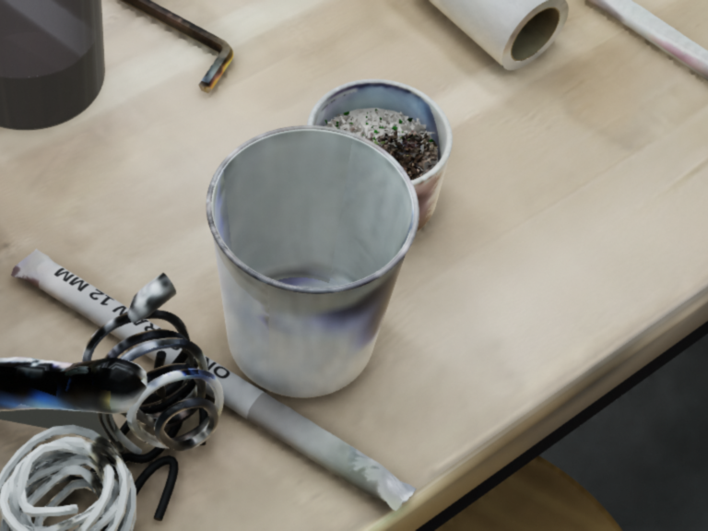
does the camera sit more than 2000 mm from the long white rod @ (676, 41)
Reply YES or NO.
NO

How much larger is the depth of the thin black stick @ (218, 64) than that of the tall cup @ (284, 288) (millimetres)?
223

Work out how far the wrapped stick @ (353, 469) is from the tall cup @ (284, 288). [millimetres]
115

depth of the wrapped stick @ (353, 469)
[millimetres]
684

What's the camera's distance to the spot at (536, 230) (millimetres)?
800

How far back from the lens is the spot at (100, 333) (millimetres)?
640

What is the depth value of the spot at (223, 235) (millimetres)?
686

